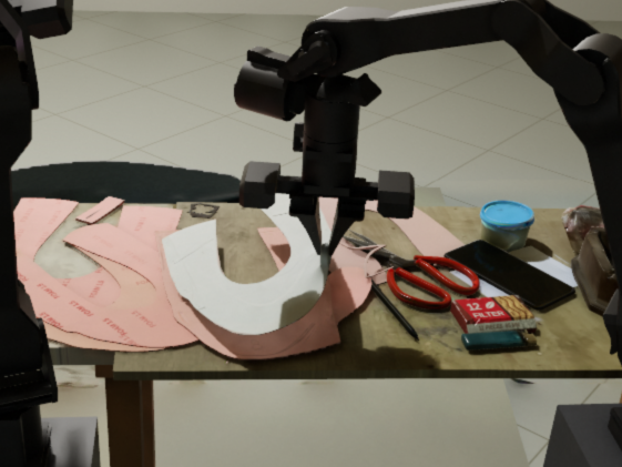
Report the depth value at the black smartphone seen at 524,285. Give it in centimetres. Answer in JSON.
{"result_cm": 121.3}
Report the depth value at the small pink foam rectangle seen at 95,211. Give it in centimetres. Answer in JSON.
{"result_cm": 133.3}
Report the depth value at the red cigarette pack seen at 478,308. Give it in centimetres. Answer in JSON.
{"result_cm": 113.8}
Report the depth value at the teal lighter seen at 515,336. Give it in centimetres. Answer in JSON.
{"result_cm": 110.2}
